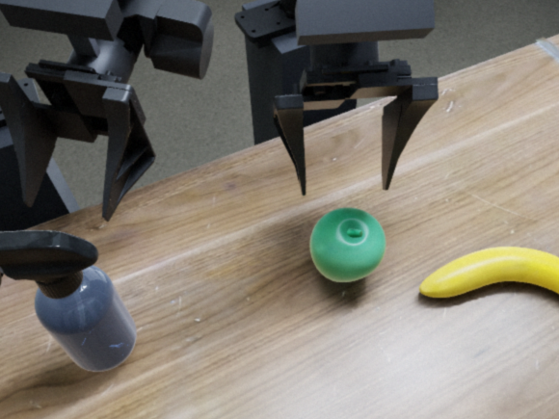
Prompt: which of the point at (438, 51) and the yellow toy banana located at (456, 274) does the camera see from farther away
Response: The point at (438, 51) is the more distant one.

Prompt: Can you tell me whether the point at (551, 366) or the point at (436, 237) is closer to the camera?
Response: The point at (551, 366), it seems.

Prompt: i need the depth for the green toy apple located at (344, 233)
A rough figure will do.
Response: Close to 19 inches.

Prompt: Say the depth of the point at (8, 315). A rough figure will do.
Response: About 21 inches from the camera.

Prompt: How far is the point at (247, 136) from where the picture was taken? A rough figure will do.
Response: The point at (247, 136) sits about 74 inches away.

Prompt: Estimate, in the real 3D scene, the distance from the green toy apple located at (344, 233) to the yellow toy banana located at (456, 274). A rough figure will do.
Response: Approximately 5 inches.

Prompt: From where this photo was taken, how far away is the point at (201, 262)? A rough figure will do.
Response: Somewhere near 22 inches.

